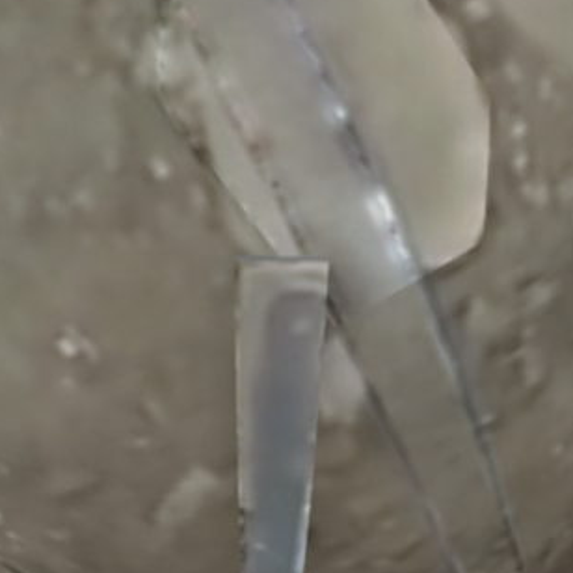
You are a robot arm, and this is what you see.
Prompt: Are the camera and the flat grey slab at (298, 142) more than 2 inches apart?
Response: Yep

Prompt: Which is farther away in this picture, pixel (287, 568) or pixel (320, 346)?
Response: Farther: pixel (287, 568)

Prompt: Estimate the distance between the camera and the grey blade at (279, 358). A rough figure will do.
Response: Approximately 3 inches.

